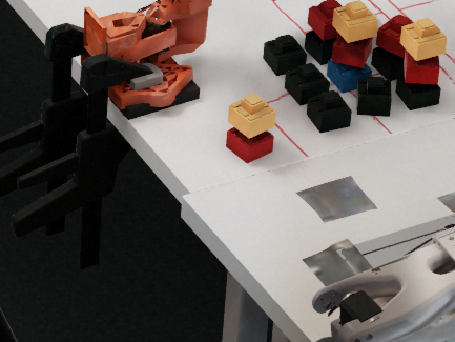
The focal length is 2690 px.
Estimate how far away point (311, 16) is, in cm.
267.0
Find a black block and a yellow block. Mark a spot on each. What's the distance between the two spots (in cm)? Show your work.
Black block: at (284, 48), depth ≈ 265.6 cm
Yellow block: at (251, 109), depth ≈ 252.6 cm
Difference across the image ≈ 7.1 cm
Depth difference = 265.6 - 252.6 = 13.0 cm
Distance = √(difference across the image² + depth difference²) = √(7.1² + 13.0²) = 14.8 cm
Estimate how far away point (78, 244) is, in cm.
359.9
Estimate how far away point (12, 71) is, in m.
3.906
